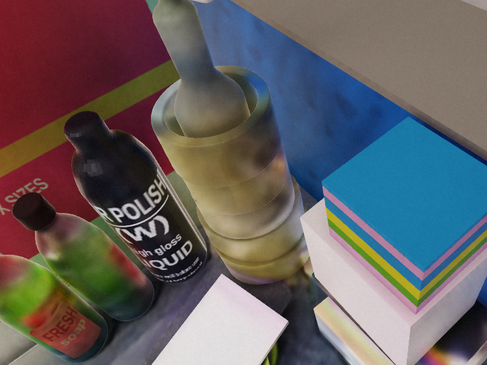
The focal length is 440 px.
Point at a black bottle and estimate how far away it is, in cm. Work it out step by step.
Position in the image: (146, 196)
Endpoints: (111, 227), (173, 189)
Apparent size = √((173 - 111)² + (227 - 189)²) = 73 px
True size ≈ 7.0 cm
Depth = focal length · true size / apparent size = 440 · 7.0 / 73 = 42.2 cm
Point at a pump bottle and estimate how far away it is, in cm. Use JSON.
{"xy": [199, 97], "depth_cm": 32.9}
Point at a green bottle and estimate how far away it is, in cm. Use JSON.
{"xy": [112, 278], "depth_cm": 45.1}
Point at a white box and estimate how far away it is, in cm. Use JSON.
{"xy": [377, 313], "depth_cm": 32.9}
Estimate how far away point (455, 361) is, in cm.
37.3
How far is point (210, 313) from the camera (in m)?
0.467
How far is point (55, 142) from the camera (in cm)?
42.2
